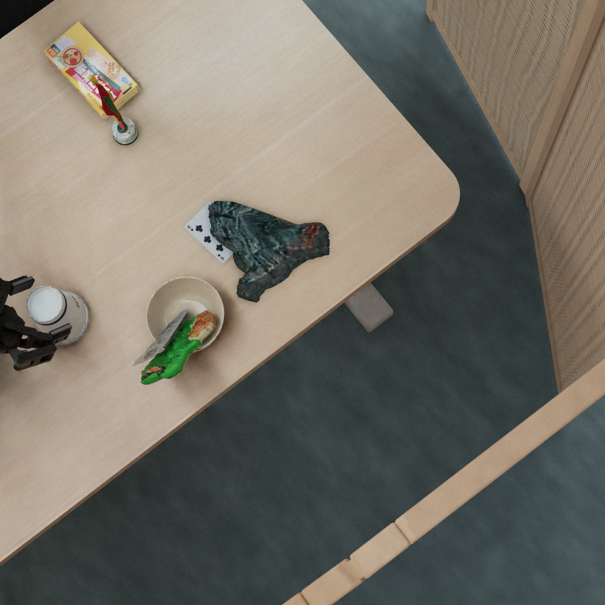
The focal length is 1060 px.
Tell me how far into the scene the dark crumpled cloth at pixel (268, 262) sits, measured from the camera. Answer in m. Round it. 1.6
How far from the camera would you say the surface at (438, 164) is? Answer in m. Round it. 1.6
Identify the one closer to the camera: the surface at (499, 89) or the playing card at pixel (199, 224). playing card at pixel (199, 224)
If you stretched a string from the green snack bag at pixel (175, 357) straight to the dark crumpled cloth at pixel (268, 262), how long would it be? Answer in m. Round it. 0.2
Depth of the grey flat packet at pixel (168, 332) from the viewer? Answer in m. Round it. 1.5
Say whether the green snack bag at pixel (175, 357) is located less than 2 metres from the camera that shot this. yes
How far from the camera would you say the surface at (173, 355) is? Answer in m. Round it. 1.5
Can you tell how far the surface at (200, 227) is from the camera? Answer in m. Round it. 1.6
